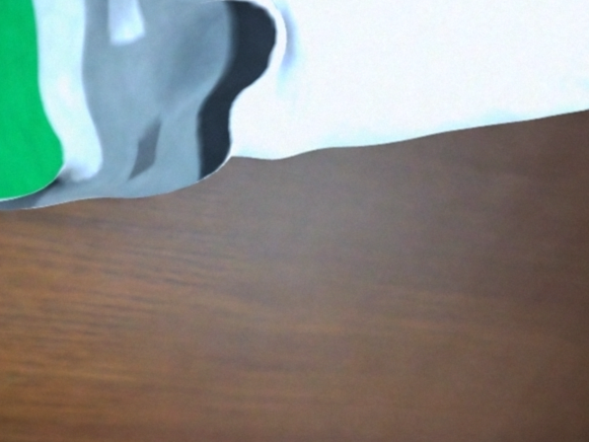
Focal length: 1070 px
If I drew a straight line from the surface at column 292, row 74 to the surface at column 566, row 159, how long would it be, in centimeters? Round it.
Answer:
Approx. 11 cm.
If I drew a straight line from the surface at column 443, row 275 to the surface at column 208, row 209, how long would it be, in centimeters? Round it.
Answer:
Approx. 7 cm.
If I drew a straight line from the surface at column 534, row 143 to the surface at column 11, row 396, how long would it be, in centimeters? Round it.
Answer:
Approx. 14 cm.
